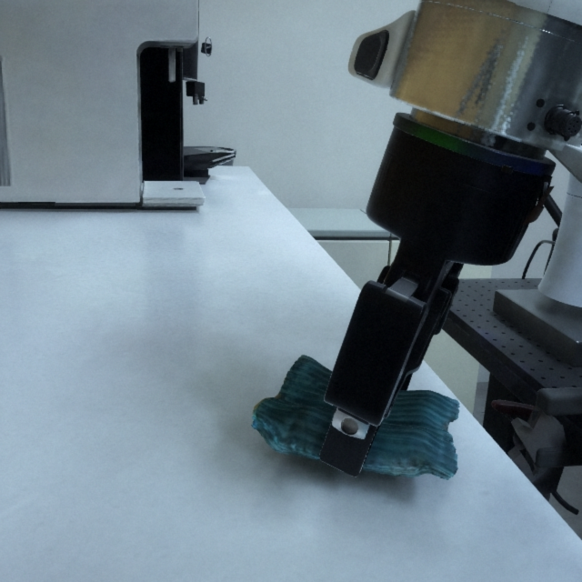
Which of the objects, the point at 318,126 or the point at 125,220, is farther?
the point at 318,126

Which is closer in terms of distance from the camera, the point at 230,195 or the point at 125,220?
the point at 125,220

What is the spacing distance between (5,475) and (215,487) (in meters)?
0.108

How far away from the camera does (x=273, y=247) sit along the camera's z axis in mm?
843

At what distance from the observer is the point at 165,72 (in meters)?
1.270

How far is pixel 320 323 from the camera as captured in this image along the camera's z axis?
575 millimetres

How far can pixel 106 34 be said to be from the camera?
95.4cm

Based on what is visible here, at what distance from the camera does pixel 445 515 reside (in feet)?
1.046

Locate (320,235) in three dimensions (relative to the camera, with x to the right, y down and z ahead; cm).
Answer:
(8.4, -15.7, 188.3)

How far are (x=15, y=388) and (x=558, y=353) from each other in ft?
2.185

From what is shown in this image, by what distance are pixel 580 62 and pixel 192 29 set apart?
820mm

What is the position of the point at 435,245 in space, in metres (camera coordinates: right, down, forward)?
(0.063, -0.020, 0.287)

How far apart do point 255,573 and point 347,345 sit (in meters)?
0.103

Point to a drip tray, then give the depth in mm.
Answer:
(182, 198), 1046 mm

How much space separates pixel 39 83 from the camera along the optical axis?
0.956 metres

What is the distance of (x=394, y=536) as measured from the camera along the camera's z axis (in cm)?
30.1

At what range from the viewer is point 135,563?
27.8 cm

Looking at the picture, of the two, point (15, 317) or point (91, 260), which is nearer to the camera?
point (15, 317)
